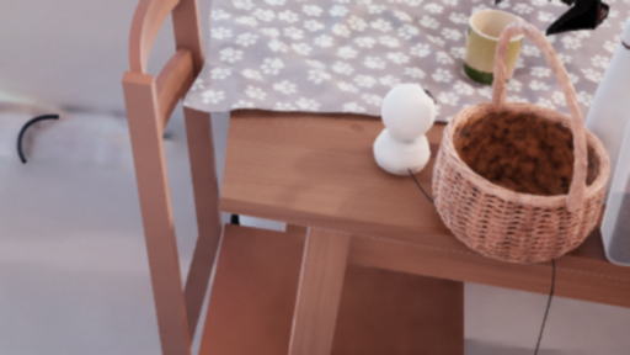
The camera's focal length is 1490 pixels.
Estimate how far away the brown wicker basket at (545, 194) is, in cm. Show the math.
Actual size ~ 23.1 cm
Edge pixels: (476, 250), (573, 87)
Size in pixels = sqrt((573 - 476)**2 + (250 - 87)**2) = 190 px
Depth = focal length * actual size / size in pixels = 1490 * 23.1 / 190 = 181.2 cm
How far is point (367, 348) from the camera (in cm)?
204.6
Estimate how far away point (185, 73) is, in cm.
203.3
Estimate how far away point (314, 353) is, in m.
1.97
